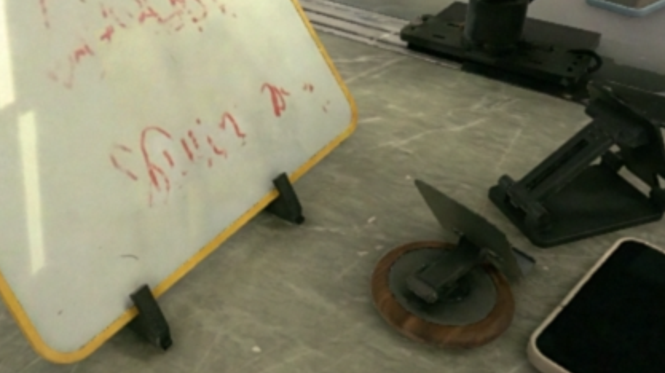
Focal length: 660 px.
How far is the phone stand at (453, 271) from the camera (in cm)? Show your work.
Actual size ≈ 9.2 cm
Edges: (420, 342), (480, 215)
Size in the image = sqrt((480 - 420)^2 + (342 - 215)^2) = 140 px
Depth = focal length * actual size / size in the image = 660 * 9.2 / 140 = 43.4 cm
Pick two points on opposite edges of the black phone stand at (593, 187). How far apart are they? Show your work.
Actual size ≈ 12.1 cm
Edges: (537, 247), (656, 122)
Size in the image = sqrt((656 - 537)^2 + (247 - 122)^2) = 173 px
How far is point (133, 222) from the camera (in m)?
0.444
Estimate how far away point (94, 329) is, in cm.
40.8
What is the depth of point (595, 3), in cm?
89.1
